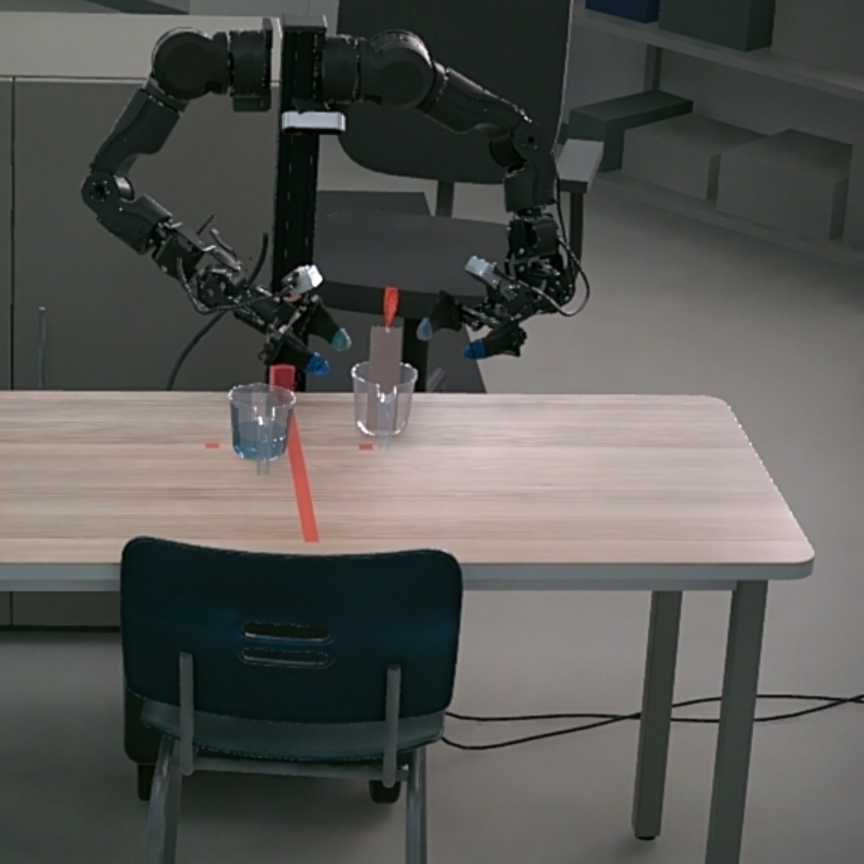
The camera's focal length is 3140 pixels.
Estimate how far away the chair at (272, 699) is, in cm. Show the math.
Physical size ≈ 40.9 cm
Opposite edges: (144, 699), (451, 699)
Size in pixels = 451 - 144 = 307 px
Depth = focal length · physical size / size in pixels = 3140 · 40.9 / 307 = 418.3 cm
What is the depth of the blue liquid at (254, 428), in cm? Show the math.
Physical size ≈ 8.2 cm
Opposite edges: (231, 424), (289, 434)
Size in pixels = √((289 - 231)² + (434 - 424)²) = 59 px
Depth = focal length · physical size / size in pixels = 3140 · 8.2 / 59 = 436.4 cm
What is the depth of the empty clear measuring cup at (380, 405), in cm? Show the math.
Physical size ≈ 8.1 cm
Opposite edges: (354, 404), (410, 407)
Size in pixels = √((410 - 354)² + (407 - 404)²) = 56 px
Depth = focal length · physical size / size in pixels = 3140 · 8.1 / 56 = 454.2 cm
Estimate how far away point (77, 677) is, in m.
5.340
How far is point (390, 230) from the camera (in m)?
6.212
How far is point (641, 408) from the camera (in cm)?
463.4
